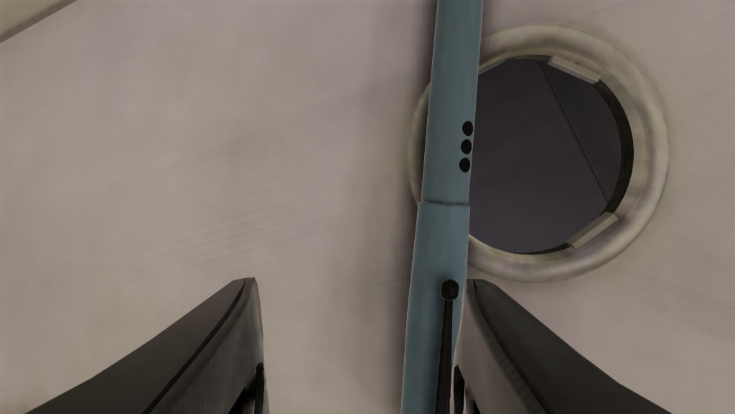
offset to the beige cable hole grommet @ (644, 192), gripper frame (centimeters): right by 7.5, then down by 2.4, then forward by 8.1
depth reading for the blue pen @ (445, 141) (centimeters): 16.6
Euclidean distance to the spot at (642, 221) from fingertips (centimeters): 11.2
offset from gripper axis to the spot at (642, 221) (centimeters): right by 7.5, then down by 3.1
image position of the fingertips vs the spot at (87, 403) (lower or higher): higher
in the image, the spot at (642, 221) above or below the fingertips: above
